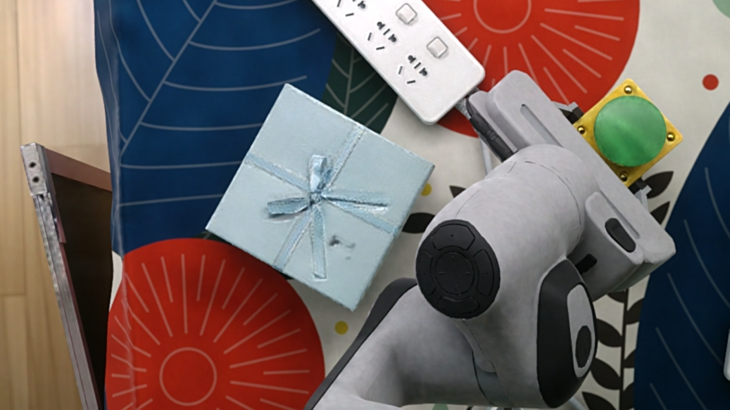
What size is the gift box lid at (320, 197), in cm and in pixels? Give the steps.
Real size ≈ 15.2 cm
Opposite edges: (245, 156), (396, 239)
Size in pixels = √((396 - 245)² + (239 - 156)²) = 172 px
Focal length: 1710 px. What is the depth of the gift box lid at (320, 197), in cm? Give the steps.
Distance = focal length × real size / size in pixels = 1710 × 15.2 / 172 = 151.1 cm
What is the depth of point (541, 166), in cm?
132.4
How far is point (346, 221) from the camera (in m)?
1.507
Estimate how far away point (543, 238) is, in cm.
126.4
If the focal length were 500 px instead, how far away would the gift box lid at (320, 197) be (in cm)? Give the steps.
Distance = focal length × real size / size in pixels = 500 × 15.2 / 172 = 44.2 cm
